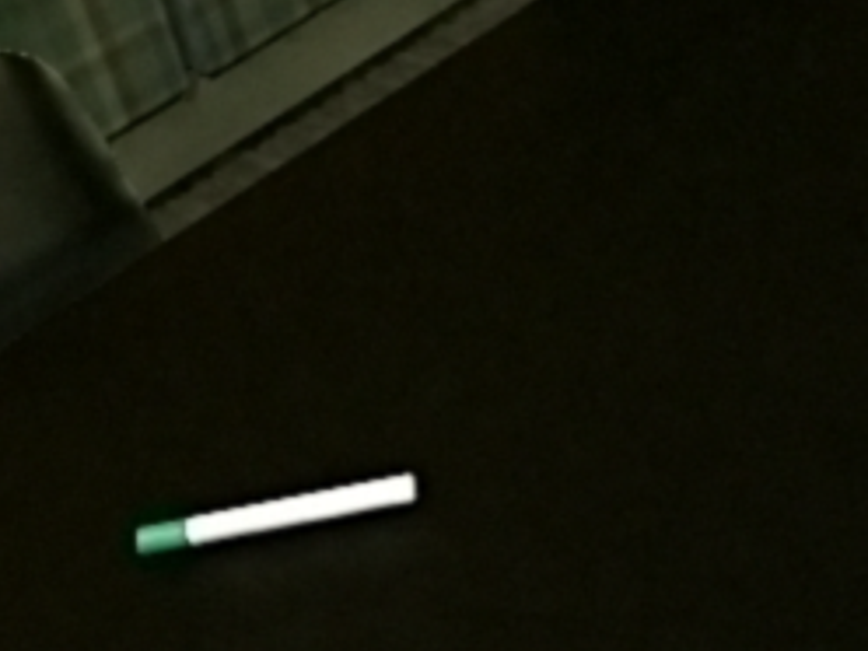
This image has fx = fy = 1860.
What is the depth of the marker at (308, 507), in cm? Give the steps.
Real size ≈ 15.7 cm
Endpoints: (137, 542), (416, 486)
Apparent size = sqrt((416 - 137)^2 + (542 - 486)^2) = 285 px
Distance from the camera = focal length * real size / apparent size = 1860 * 15.7 / 285 = 102.5 cm
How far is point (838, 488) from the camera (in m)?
0.975
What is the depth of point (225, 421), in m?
1.121
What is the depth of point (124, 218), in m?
1.515
